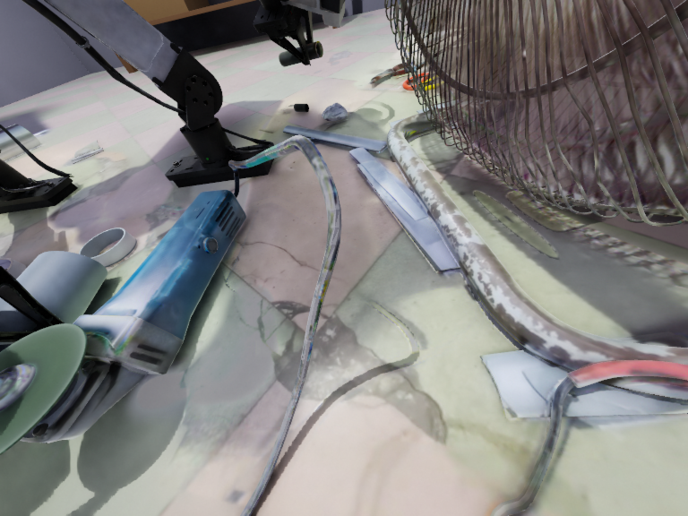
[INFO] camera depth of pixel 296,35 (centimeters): 38.4
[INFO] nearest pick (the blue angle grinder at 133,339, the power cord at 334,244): power cord
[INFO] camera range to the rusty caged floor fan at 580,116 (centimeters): 14.8
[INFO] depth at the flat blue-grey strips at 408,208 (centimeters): 28.6
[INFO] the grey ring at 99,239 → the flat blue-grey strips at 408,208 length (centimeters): 45.0
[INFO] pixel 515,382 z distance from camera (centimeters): 15.4
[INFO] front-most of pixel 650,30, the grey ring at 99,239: pixel 650,30
